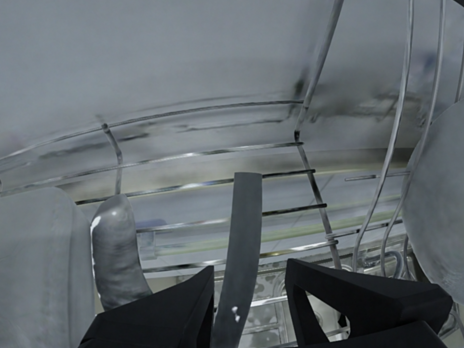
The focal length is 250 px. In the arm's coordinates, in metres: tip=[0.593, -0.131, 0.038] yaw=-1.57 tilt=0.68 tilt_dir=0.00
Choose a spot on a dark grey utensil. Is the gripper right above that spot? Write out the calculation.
Dark grey utensil: at (246, 263)
Spot straight below the gripper: (246, 277)
Error right in the image ≈ 0.000 m
Error up in the image ≈ 0.007 m
Image right, in the arm's axes = (cos(yaw), sin(yaw)) = (cos(-1.57), sin(-1.57)) = (0.001, -1.000)
Image up, in the arm's axes = (-sin(yaw), cos(yaw)) = (1.000, 0.001)
Move = error right × image right + error up × image up = 0.000 × (0.001, -1.000) + 0.007 × (1.000, 0.001) = (0.007, 0.000) m
Target = tip + move = (0.593, -0.131) + (0.007, 0.000) = (0.600, -0.131) m
Distance to move = √(0.007² + 0.000²) = 0.007 m
Lined up (within 0.02 m)? 0.007 < 0.02, so yes
